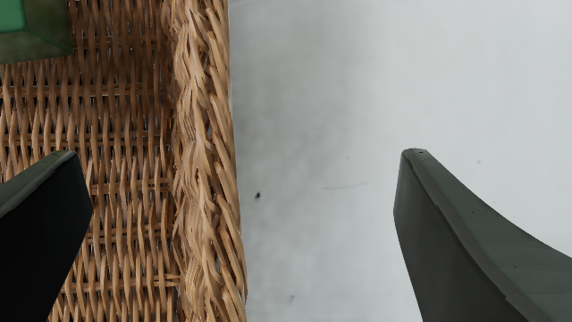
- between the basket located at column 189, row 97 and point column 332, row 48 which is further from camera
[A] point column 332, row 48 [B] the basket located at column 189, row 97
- [A] point column 332, row 48
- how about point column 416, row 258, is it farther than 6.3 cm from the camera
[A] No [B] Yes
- [B] Yes
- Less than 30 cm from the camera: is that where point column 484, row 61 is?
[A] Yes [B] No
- [A] Yes
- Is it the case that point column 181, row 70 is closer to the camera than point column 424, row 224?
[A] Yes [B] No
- [B] No
